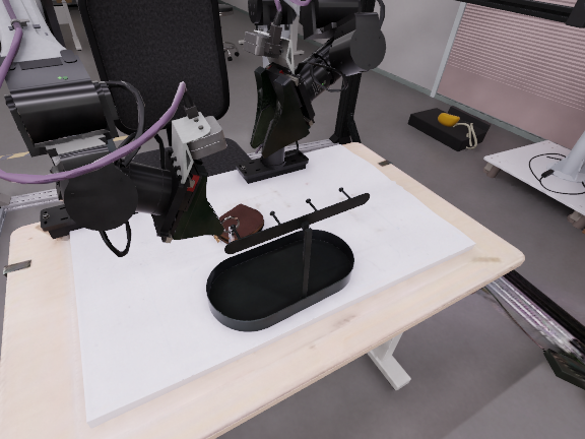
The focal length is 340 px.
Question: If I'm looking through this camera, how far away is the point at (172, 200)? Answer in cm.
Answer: Close to 37.6 cm.

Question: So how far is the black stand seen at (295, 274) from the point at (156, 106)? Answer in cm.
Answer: My estimate is 102.1 cm.

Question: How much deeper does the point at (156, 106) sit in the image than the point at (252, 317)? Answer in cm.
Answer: Just about 74.0 cm.

